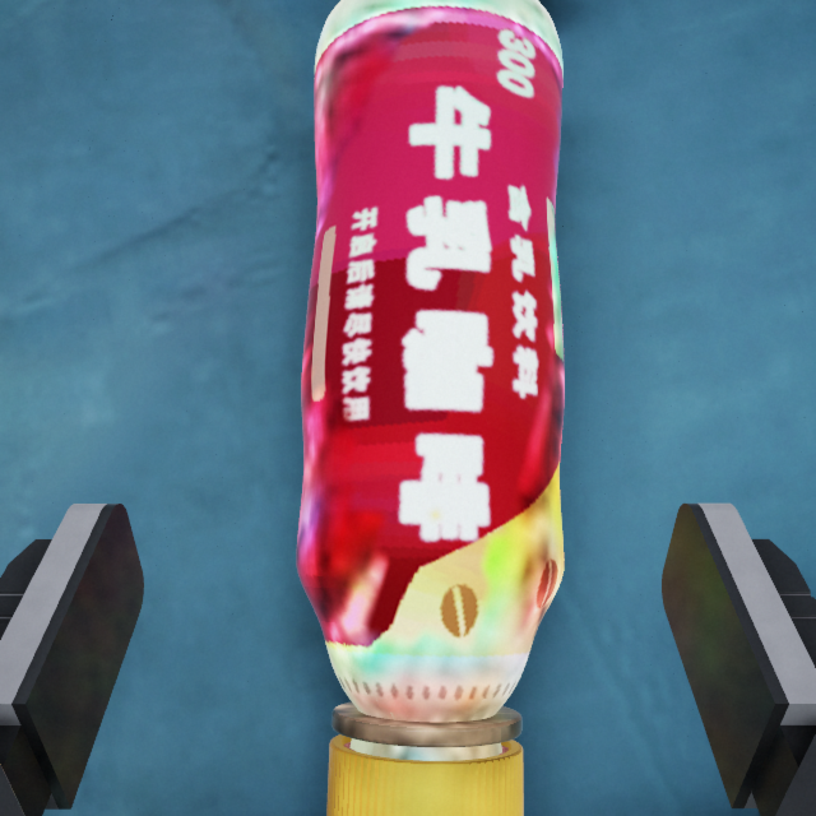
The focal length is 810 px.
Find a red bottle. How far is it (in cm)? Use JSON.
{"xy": [471, 462], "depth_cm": 14.1}
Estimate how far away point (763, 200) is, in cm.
20.8
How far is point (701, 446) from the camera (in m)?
0.194
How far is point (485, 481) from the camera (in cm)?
14.1
